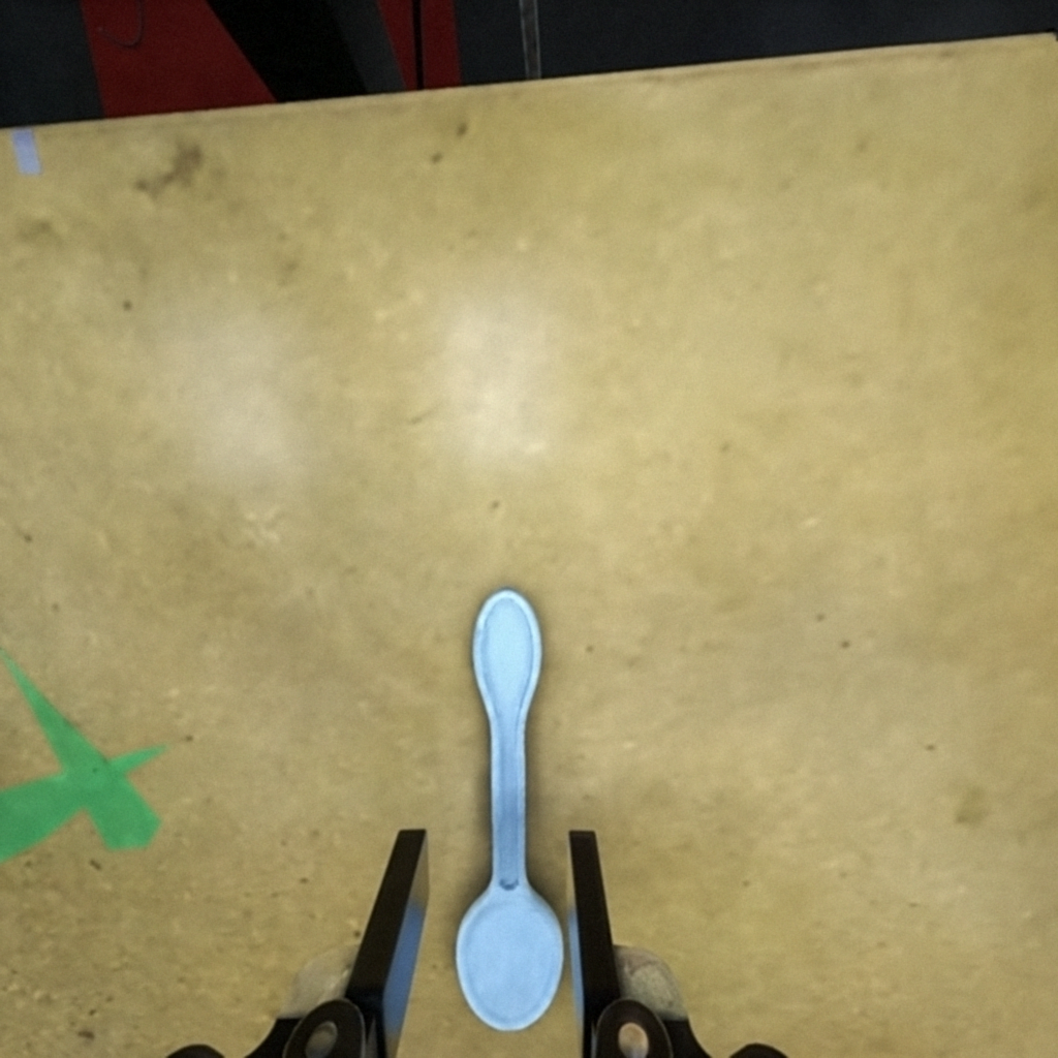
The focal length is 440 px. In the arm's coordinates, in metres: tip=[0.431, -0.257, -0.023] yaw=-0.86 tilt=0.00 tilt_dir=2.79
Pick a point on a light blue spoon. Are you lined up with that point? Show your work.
Light blue spoon: at (514, 967)
Going straight down, the gripper lands at: (500, 809)
Error right in the image ≈ 0.003 m
Error up in the image ≈ -0.064 m
Image right, in the arm's axes = (cos(yaw), sin(yaw)) = (cos(-0.86), sin(-0.86)) = (0.652, -0.758)
Image up, in the arm's axes = (-sin(yaw), cos(yaw)) = (0.758, 0.652)
Move = error right · image right + error up · image up = 0.003 · (0.652, -0.758) + (-0.064) · (0.758, 0.652) = (-0.047, -0.044) m
Goal = tip + move = (0.431, -0.257) + (-0.047, -0.044) = (0.384, -0.301) m
Length of the move = √((-0.047)² + (-0.044)²) = 0.064 m
Lined up (within 0.02 m)? 0.064 ≥ 0.02, so no
